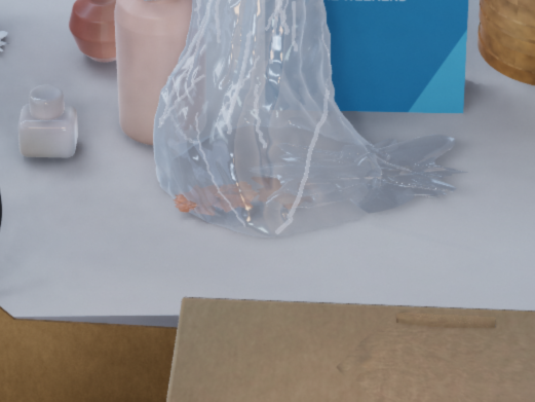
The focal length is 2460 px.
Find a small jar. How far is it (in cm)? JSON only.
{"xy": [42, 114], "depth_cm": 224.6}
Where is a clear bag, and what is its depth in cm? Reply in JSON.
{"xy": [271, 128], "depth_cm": 216.3}
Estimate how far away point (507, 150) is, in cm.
226.4
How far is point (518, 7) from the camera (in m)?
2.326
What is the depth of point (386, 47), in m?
2.288
